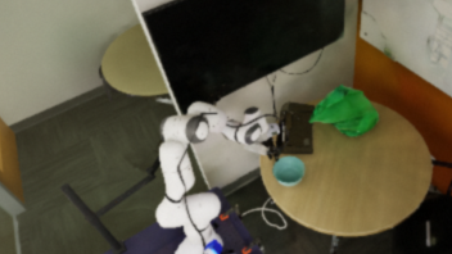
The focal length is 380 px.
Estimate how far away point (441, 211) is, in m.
2.056
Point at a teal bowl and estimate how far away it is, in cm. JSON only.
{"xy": [294, 173], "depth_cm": 203.9}
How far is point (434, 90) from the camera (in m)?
2.174
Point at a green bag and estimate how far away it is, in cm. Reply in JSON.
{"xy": [352, 114], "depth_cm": 210.9}
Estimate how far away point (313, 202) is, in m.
1.917
